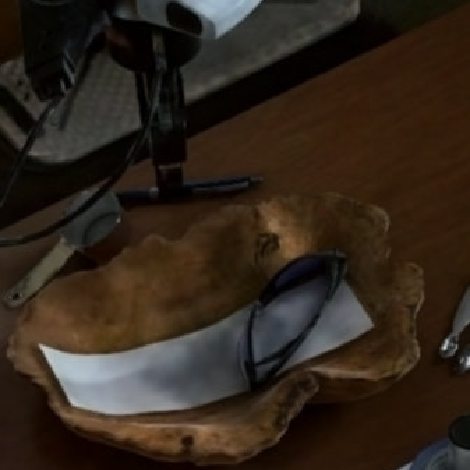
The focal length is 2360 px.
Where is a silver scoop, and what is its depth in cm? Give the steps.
Pixel: (99, 237)
Endpoints: (8, 303), (126, 213)
Apparent span = √((126 - 8)² + (303 - 213)²) = 148 px
Actual span ≈ 11.7 cm
Depth = focal length × actual span / apparent span = 2360 × 11.7 / 148 = 186.6 cm
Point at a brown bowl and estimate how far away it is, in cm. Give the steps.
Pixel: (131, 307)
Endpoints: (54, 411), (391, 262)
Apparent span = √((391 - 54)² + (411 - 262)²) = 368 px
Actual span ≈ 28.4 cm
Depth = focal length × actual span / apparent span = 2360 × 28.4 / 368 = 182.1 cm
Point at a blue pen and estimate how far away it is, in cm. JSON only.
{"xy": [179, 191], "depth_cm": 191.6}
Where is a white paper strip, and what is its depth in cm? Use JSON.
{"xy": [112, 378], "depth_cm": 175.3}
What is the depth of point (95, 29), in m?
1.76
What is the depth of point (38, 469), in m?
1.72
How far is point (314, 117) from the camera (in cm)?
197.8
